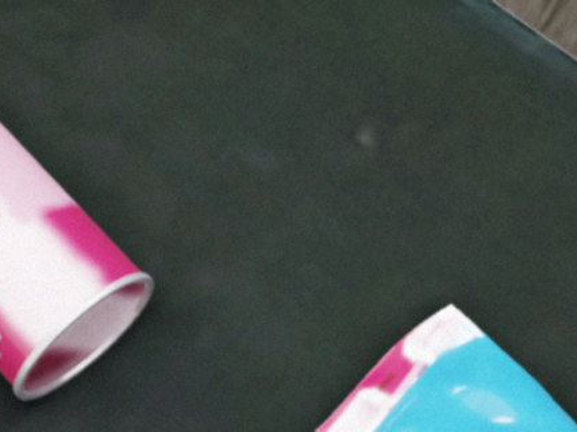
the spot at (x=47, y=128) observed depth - 40.0 centimeters
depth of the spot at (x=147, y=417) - 36.0 centimeters
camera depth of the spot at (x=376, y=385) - 36.2 centimeters
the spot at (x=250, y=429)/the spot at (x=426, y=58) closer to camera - the spot at (x=250, y=429)
